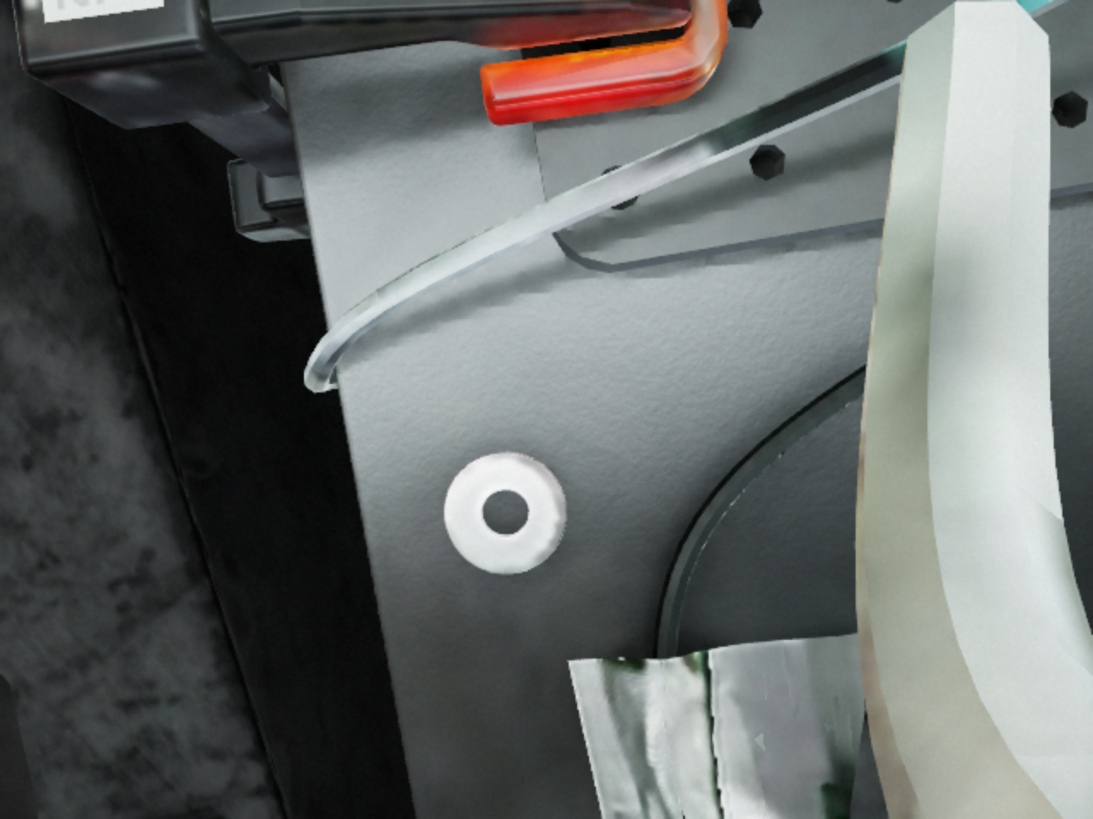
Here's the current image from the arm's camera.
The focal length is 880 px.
How wide is the washer, so I know how far to open the claw? Use cm. Return JSON.
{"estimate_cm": 2.2}
depth from camera for the washer
Use cm. Return JSON.
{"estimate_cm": 16.2}
